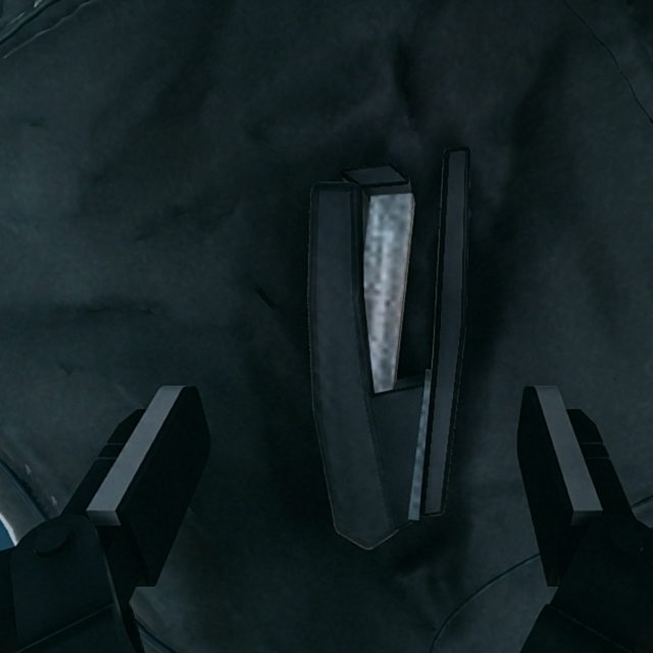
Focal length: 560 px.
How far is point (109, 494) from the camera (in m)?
0.099
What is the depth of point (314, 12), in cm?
18.4
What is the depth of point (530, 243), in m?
0.197
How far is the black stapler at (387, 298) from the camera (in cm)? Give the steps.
Real size ≈ 12.4 cm
Opposite edges: (380, 543), (391, 163)
Apparent size = √((391 − 380)² + (543 − 163)²) = 380 px
Depth = focal length × real size / apparent size = 560 × 12.4 / 380 = 18.3 cm
